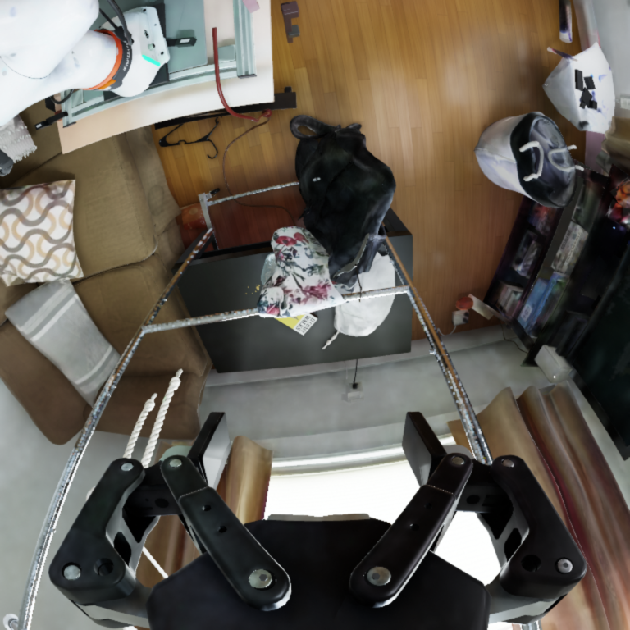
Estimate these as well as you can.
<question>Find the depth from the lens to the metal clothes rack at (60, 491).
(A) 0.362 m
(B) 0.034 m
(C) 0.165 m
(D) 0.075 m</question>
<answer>(A) 0.362 m</answer>
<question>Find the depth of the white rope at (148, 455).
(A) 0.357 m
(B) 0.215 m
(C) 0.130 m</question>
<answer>(A) 0.357 m</answer>
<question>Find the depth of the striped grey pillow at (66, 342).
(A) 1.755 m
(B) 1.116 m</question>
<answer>(B) 1.116 m</answer>
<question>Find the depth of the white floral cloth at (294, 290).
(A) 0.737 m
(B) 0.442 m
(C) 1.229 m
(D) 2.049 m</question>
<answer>(A) 0.737 m</answer>
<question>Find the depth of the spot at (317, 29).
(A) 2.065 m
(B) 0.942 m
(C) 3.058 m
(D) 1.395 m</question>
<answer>(B) 0.942 m</answer>
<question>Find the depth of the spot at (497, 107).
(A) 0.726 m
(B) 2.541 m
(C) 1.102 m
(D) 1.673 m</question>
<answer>(C) 1.102 m</answer>
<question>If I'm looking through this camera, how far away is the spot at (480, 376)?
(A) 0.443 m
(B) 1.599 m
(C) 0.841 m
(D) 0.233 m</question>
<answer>(B) 1.599 m</answer>
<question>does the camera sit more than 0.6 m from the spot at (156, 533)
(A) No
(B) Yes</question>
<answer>(B) Yes</answer>
